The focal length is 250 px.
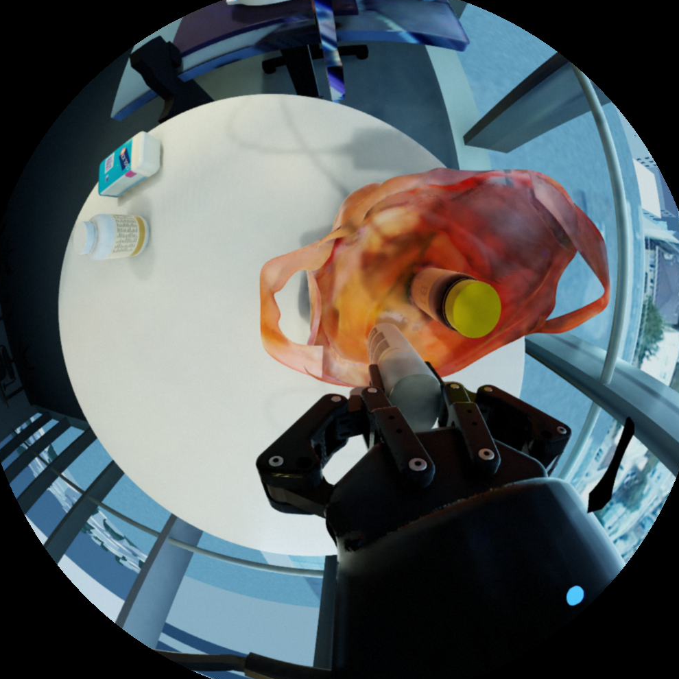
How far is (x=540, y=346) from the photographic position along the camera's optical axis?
0.730 m

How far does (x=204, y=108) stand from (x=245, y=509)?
2.204 feet

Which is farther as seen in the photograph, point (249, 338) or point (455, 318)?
point (249, 338)

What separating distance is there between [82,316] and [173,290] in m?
0.264

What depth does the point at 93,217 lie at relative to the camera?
155 millimetres

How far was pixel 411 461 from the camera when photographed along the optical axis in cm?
7.0

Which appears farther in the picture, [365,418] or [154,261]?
[154,261]

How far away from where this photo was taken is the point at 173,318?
27.6 centimetres

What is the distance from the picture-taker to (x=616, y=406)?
35.0 cm

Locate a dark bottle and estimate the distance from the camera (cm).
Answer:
[428, 291], 19.3 cm

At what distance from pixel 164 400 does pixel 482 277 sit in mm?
470

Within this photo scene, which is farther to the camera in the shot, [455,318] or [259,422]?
[259,422]

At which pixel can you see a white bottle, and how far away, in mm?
[115, 235], 181 mm

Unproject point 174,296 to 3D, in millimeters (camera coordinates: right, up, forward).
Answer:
(-210, 55, 266)

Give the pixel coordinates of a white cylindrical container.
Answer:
(380, 336)

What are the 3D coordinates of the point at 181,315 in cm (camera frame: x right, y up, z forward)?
(-20.2, 3.1, 27.4)

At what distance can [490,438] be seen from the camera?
0.075 metres

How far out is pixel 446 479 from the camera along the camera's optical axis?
68 mm

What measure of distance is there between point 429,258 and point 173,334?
32.9 centimetres

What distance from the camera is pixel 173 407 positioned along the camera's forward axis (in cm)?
32.2
